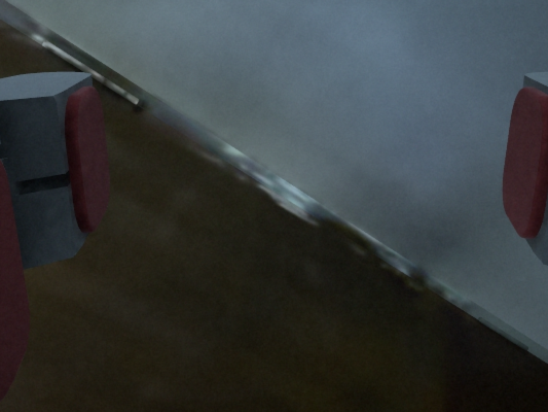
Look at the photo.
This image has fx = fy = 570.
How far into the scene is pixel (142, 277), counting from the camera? about 61 centimeters
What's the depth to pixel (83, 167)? about 12 centimeters
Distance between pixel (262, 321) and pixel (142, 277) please about 16 centimeters
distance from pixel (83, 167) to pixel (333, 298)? about 68 centimeters
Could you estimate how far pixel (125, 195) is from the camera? about 65 centimeters
